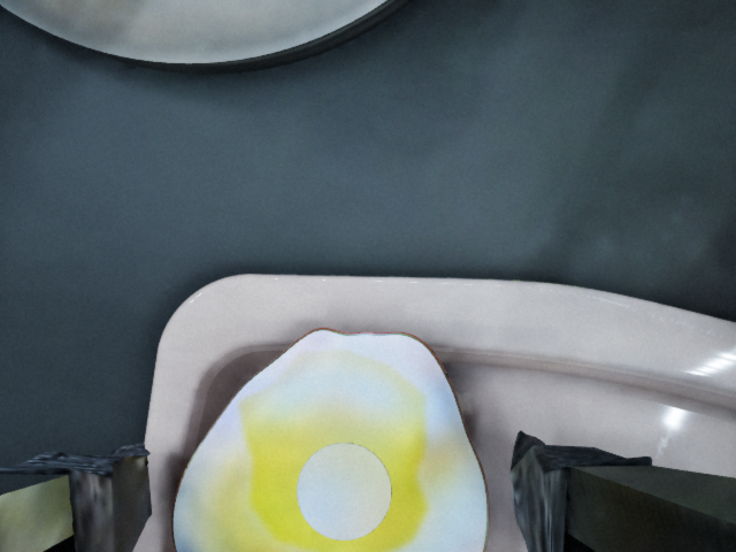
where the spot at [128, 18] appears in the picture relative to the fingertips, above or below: above
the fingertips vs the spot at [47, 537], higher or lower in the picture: higher
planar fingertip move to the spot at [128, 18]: 3.2 centimeters to the left; 7.4 centimeters up
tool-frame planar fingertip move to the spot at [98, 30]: 3.9 centimeters to the left; 7.3 centimeters up
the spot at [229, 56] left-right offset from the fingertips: 1.8 centimeters to the left
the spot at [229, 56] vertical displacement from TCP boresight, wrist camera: 6.8 centimeters up
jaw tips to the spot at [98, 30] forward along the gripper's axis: 1.6 centimeters
